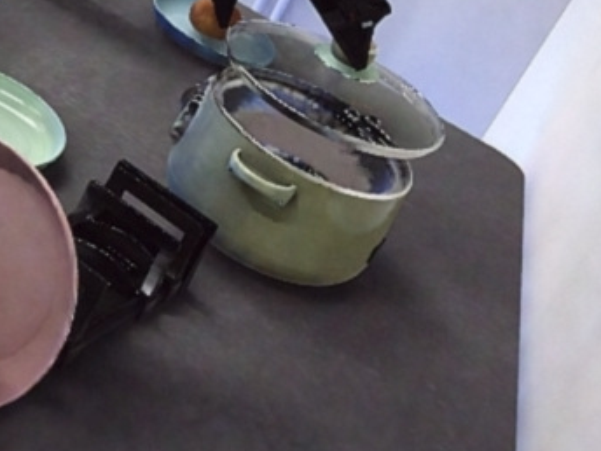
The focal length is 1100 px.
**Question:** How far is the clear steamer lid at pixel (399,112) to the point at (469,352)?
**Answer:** 31.2 cm

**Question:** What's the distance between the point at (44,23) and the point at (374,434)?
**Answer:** 70.9 cm

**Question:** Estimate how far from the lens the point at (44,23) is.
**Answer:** 138.7 cm

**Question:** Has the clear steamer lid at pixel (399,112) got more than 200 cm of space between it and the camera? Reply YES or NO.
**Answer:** NO

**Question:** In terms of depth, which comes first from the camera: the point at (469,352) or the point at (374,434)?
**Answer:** the point at (374,434)

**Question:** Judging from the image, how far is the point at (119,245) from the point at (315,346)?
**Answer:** 21.6 cm

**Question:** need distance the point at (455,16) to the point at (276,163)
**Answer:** 150.0 cm

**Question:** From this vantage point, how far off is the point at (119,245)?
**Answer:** 101.5 cm

